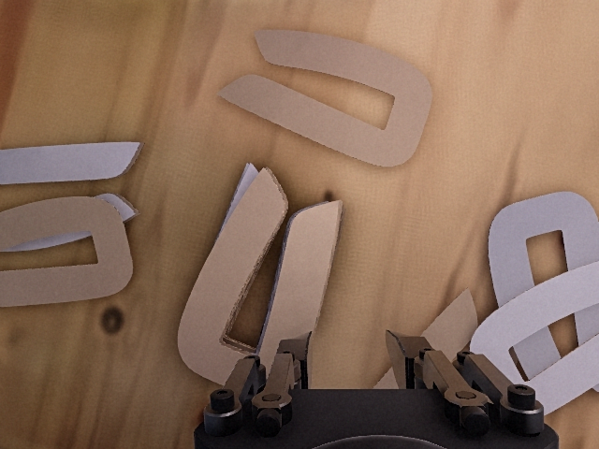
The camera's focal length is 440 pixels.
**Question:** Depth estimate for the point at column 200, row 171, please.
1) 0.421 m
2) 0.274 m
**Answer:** 2

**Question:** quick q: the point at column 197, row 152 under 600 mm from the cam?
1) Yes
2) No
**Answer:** 1

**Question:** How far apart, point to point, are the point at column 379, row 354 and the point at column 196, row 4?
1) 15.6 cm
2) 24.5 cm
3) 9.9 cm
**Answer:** 2

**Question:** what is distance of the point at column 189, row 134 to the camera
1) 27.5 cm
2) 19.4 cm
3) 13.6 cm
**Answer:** 1

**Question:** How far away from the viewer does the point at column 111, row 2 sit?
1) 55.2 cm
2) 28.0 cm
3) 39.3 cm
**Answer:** 2

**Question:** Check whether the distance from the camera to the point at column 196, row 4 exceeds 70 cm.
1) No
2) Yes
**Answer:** 1

